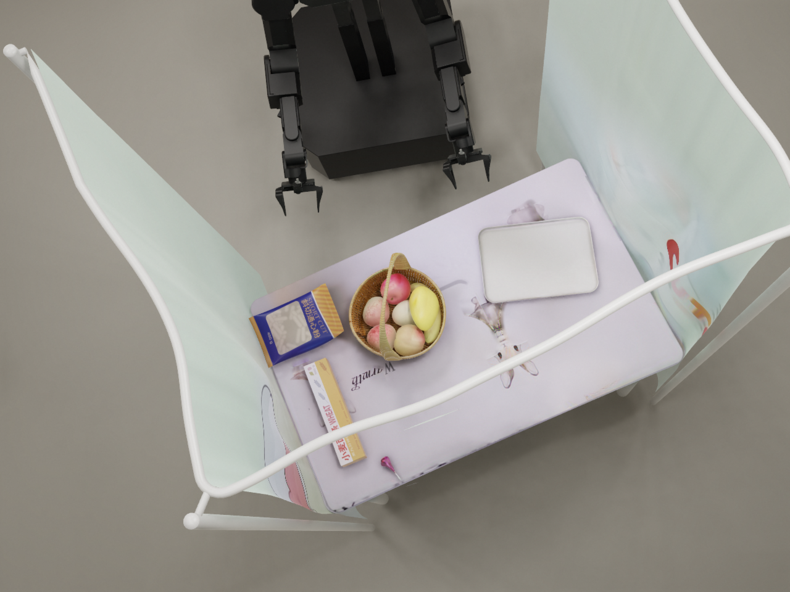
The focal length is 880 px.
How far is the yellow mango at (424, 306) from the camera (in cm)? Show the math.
True size: about 11.7 cm
Edge pixels: (424, 286), (424, 330)
Apparent size = 330 - 286 = 44 px
Distance = focal length * true size / apparent size = 880 * 11.7 / 44 = 234.0 cm
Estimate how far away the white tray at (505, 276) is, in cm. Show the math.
True size: about 30.3 cm
Edge pixels: (480, 266), (594, 253)
Apparent size = sqrt((594 - 480)^2 + (266 - 253)^2) = 115 px
Distance = focal length * true size / apparent size = 880 * 30.3 / 115 = 231.9 cm
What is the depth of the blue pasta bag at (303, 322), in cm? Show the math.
True size: about 22.6 cm
Edge pixels: (259, 343), (335, 308)
Apparent size = sqrt((335 - 259)^2 + (343 - 308)^2) = 84 px
Distance = focal length * true size / apparent size = 880 * 22.6 / 84 = 236.8 cm
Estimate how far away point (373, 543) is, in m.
2.955
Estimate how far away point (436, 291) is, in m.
2.333
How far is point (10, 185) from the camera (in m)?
3.484
